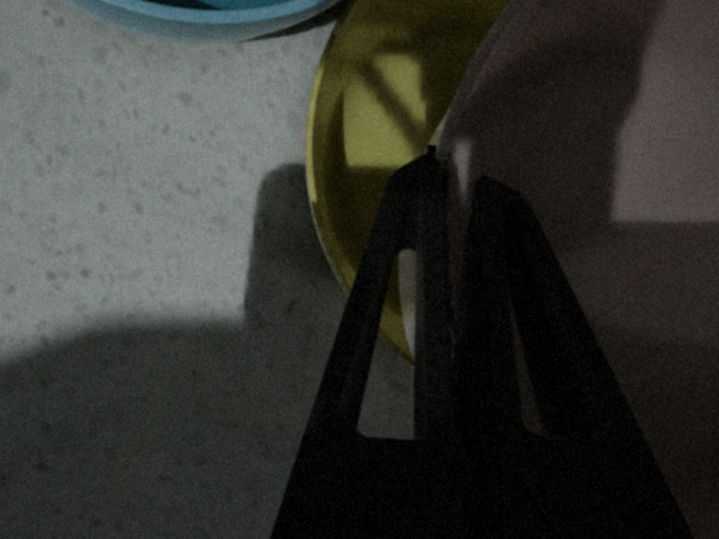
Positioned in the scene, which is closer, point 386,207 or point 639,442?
point 639,442

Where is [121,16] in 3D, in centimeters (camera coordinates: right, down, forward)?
(-4.7, -5.0, 16.5)

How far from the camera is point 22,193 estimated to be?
0.682 feet

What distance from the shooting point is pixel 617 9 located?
156 millimetres

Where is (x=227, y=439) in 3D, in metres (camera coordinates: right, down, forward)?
(-0.035, 0.045, 0.221)

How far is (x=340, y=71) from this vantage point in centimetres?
20.8

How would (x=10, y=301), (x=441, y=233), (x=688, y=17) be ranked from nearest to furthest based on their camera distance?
1. (x=441, y=233)
2. (x=688, y=17)
3. (x=10, y=301)

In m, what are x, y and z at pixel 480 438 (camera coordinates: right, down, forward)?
(0.011, 0.016, 0.079)

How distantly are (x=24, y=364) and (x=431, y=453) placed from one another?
6.39 inches

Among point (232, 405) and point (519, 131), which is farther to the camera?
point (232, 405)

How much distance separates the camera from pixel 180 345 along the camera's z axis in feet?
0.716

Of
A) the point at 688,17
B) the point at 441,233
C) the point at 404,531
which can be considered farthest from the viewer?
the point at 688,17

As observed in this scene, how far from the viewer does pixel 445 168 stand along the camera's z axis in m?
0.113

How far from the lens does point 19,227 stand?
8.18 inches

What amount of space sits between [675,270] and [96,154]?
0.141m

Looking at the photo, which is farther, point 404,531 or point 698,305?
point 698,305

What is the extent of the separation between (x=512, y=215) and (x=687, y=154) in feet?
0.276

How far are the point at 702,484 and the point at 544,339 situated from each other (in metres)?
0.093

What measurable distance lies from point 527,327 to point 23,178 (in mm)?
148

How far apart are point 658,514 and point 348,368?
0.030 m

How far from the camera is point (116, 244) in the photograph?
214 millimetres

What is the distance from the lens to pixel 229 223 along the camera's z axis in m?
0.221

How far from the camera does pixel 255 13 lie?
0.542 feet
